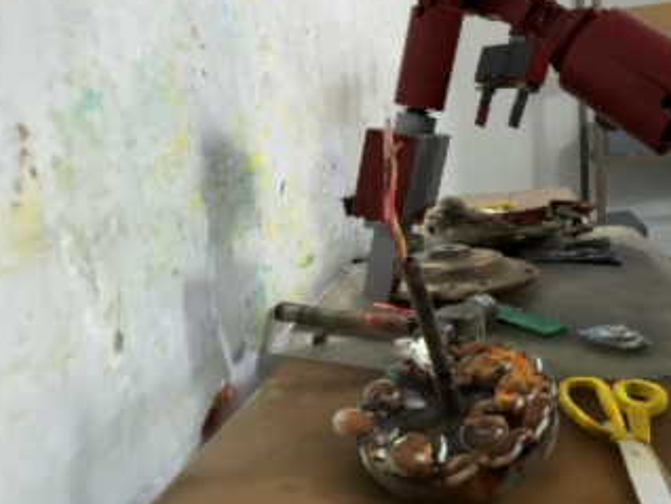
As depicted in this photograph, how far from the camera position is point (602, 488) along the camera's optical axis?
1.316ft

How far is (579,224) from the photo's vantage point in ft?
3.49

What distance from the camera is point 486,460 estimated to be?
384mm

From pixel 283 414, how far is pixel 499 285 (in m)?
0.35

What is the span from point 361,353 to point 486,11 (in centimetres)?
34.0

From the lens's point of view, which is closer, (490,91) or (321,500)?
(321,500)

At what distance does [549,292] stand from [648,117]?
0.39 m

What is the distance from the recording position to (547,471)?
1.397 ft

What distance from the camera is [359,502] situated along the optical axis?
41.0 centimetres

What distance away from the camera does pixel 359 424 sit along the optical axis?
17.14 inches

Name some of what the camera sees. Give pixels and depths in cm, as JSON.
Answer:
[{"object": "hammer", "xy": [340, 319], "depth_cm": 75.2}, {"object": "copper wound stator", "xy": [499, 435], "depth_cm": 39.0}]

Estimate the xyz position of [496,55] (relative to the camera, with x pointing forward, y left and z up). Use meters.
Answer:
(1.346, -0.318, 0.387)

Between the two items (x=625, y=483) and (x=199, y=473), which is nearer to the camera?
(x=625, y=483)

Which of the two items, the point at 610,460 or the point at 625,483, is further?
the point at 610,460

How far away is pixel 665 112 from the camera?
47.4 centimetres

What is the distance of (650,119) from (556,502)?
0.900 ft

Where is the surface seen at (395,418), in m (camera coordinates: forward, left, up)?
(0.447, -0.040, -0.112)

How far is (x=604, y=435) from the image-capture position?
0.45 metres
